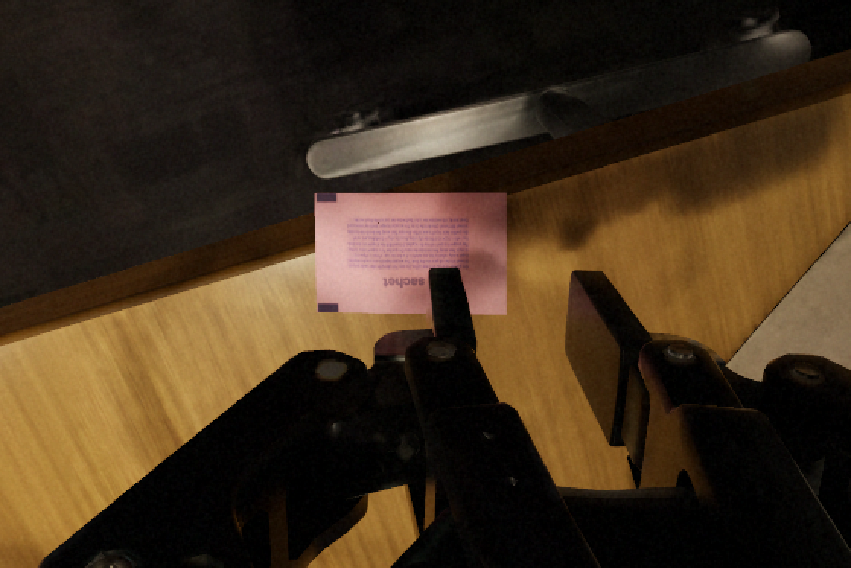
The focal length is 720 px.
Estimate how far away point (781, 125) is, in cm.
19.0
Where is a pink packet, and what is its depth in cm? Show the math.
Position in the image: (405, 233)
Edge pixels: (315, 254), (506, 254)
Apparent span = 506 - 315 = 191 px
Real span ≈ 5.3 cm
Distance = focal length * real span / apparent span = 720 * 5.3 / 191 = 20.0 cm
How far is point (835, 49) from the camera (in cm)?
94.6
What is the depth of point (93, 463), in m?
0.225
